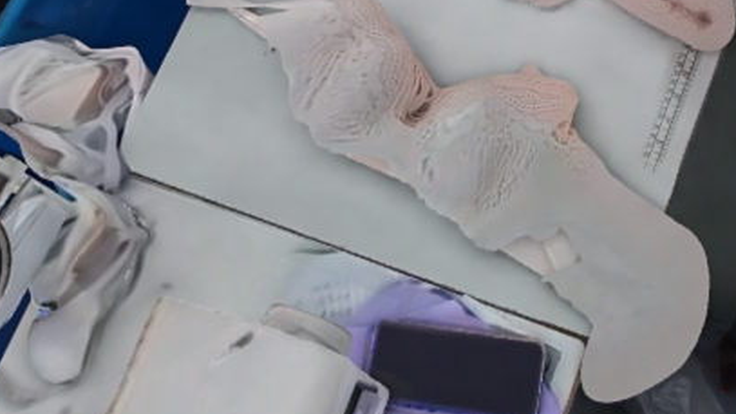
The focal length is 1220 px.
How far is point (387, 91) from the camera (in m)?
1.18
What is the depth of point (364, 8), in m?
1.20
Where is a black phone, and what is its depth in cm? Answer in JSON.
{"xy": [436, 355], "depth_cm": 114.0}
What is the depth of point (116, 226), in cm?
120.5
